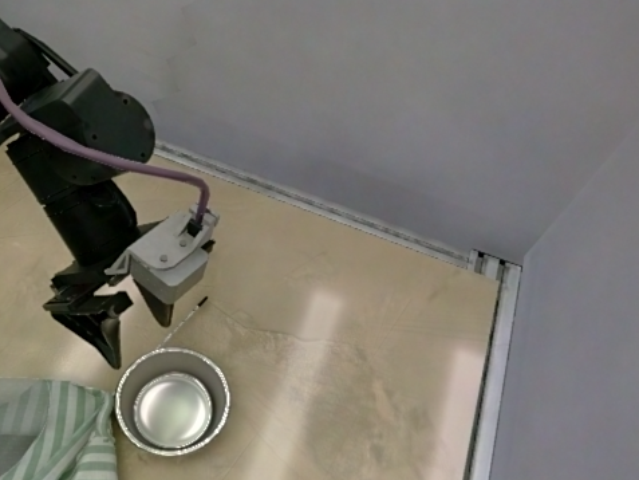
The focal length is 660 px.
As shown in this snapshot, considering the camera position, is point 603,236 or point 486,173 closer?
point 603,236

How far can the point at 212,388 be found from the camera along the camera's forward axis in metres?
0.696

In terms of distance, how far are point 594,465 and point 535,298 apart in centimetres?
30.7

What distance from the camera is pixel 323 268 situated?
0.822 m

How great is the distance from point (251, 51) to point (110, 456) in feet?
1.569

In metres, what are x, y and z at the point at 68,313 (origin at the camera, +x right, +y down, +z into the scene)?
(-0.199, 0.058, 0.507)

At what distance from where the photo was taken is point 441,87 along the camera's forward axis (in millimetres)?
743

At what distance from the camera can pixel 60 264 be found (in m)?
0.756

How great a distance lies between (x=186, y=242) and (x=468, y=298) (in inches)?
18.75

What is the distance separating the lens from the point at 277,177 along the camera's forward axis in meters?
0.944

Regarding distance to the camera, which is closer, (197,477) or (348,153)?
(197,477)

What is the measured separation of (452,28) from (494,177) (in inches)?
8.23

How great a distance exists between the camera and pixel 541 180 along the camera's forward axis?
2.631 ft

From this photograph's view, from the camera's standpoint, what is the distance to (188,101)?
88.1 cm

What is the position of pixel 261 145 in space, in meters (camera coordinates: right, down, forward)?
(-0.080, -0.128, 0.902)

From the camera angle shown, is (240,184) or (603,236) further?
(240,184)

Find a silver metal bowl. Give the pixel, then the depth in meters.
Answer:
[164, 421], 0.672 meters

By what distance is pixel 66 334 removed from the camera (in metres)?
0.708
